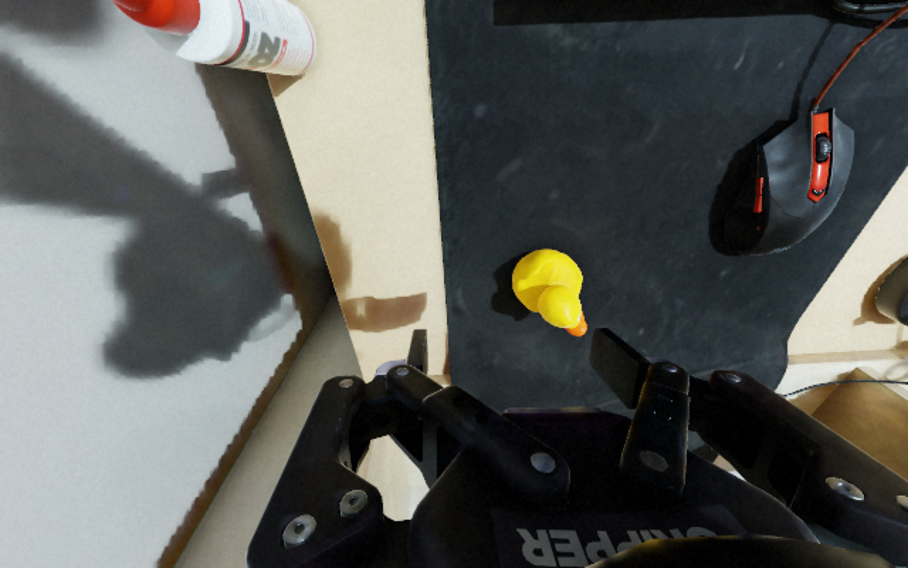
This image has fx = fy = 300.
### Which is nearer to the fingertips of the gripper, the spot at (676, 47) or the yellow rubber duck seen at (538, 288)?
Pretty sure it's the yellow rubber duck seen at (538, 288).

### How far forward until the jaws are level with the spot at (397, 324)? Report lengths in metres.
0.161 metres from the fingertips.

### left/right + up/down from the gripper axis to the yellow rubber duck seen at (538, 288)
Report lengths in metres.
The in-plane displacement from the gripper axis to the yellow rubber duck seen at (538, 288) amounts to 0.053 metres right and 0.011 metres down.

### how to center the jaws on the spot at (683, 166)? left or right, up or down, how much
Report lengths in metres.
Shift 0.168 metres right and 0.096 metres up.

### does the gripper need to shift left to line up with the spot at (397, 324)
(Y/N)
Y

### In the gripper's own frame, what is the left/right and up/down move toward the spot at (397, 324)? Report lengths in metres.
The alignment correction needed for the spot at (397, 324) in the tool frame is 0.086 metres left and 0.067 metres down.

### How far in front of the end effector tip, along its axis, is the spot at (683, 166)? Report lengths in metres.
0.112 metres more.

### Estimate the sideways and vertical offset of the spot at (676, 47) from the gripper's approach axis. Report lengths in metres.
To center the spot at (676, 47) on the tool axis, the gripper moves 0.130 metres right and 0.172 metres up.

